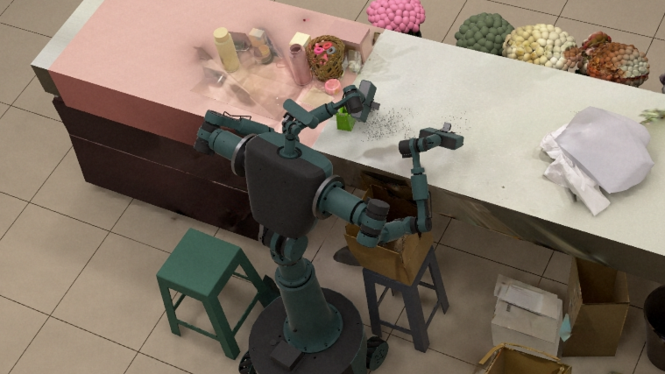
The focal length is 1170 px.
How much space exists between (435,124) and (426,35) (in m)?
1.62

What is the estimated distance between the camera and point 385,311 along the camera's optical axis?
5160mm

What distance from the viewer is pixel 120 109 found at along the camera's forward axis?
516.3 centimetres

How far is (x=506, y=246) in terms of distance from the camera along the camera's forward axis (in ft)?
17.27

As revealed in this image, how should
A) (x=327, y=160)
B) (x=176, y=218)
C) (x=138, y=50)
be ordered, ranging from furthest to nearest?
(x=176, y=218) > (x=138, y=50) > (x=327, y=160)

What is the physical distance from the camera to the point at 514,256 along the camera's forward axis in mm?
5225

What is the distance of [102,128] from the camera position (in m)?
5.38

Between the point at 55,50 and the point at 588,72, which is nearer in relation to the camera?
the point at 588,72

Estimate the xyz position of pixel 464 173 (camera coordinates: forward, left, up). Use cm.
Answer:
(445.7, -50.5, 5.0)

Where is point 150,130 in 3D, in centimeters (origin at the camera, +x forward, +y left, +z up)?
(517.8, 80.8, 25.2)

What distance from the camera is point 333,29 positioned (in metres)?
4.87

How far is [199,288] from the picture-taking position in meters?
4.84

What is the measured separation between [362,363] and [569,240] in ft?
3.50

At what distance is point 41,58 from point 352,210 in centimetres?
195.7

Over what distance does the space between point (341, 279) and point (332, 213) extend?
1273 mm

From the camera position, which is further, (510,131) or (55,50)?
(55,50)

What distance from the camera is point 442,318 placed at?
16.705ft
